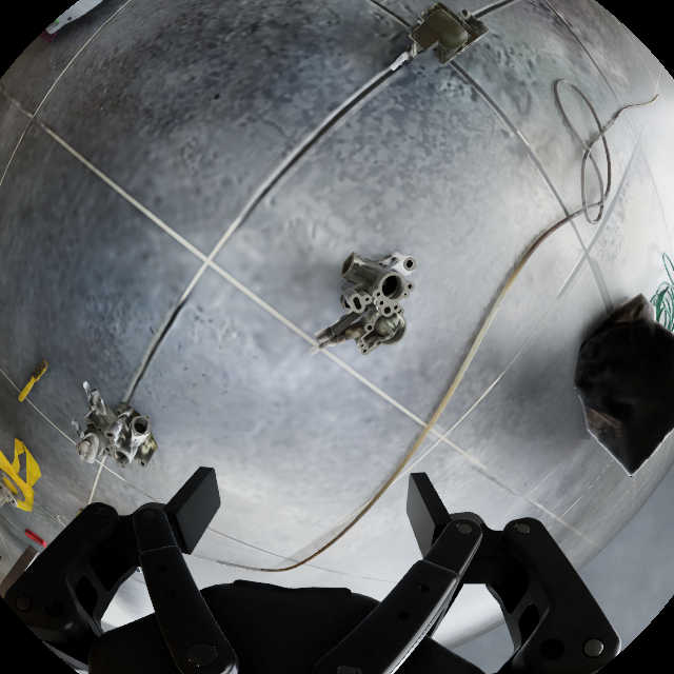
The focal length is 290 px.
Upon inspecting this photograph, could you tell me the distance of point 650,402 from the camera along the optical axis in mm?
254

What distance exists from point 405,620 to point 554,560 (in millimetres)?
45

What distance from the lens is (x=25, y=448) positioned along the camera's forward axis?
0.33 meters

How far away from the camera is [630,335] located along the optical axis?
0.33 metres

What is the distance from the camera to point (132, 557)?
2.40 inches

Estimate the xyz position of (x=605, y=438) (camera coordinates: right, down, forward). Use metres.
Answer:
(0.566, 0.215, 0.406)

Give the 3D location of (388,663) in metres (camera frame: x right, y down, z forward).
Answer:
(0.009, 0.057, 0.027)

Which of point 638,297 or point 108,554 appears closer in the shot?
point 108,554

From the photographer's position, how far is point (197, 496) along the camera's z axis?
94 millimetres

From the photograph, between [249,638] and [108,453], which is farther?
[108,453]

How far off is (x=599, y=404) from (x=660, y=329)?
19.5 centimetres

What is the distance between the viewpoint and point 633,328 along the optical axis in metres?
0.33

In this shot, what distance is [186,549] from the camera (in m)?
0.08

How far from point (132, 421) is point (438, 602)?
399mm

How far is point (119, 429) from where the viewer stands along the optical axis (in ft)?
0.95

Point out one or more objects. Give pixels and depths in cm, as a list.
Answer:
- black angular chunk (621,348): 33.1 cm
- yellow bag (33,466): 34.6 cm
- carburettor (381,326): 32.5 cm

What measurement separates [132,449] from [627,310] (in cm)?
86.1

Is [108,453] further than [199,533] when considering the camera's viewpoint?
Yes
